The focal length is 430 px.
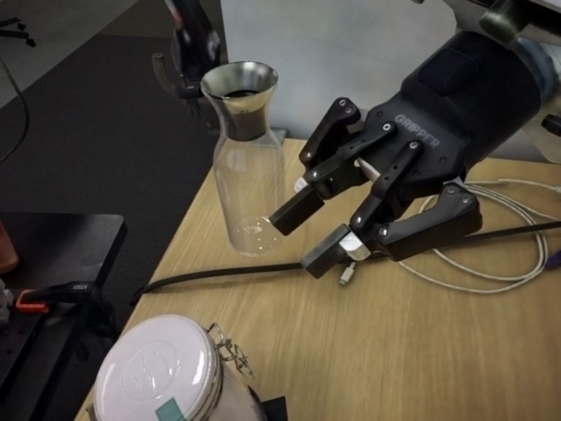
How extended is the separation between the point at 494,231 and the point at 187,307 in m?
0.430

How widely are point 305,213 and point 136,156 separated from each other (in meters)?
1.853

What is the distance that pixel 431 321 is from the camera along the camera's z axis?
0.522 m

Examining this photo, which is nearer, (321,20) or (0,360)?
(0,360)

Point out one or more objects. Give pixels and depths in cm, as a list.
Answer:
- black power cable [165,282]: 56.3 cm
- clear carafe [263,168]: 49.4 cm
- white canister [134,370]: 31.2 cm
- coffee carafe funnel [227,88]: 48.4 cm
- white charger cable [538,240]: 59.8 cm

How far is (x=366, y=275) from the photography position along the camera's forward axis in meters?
0.576

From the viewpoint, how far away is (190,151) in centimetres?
201.6

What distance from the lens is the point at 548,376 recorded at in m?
0.468

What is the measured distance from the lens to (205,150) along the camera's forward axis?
2019mm

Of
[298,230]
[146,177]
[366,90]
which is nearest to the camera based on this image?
[298,230]

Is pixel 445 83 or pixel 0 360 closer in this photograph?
pixel 445 83

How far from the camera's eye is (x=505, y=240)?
609mm

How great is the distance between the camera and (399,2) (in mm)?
630

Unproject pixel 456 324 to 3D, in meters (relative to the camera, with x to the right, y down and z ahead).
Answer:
(0.211, 0.137, 0.519)

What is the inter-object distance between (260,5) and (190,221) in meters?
0.357

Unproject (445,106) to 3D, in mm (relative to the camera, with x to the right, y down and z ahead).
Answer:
(97, -61, 254)

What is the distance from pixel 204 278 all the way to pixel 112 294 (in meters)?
1.001

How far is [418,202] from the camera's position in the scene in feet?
2.205
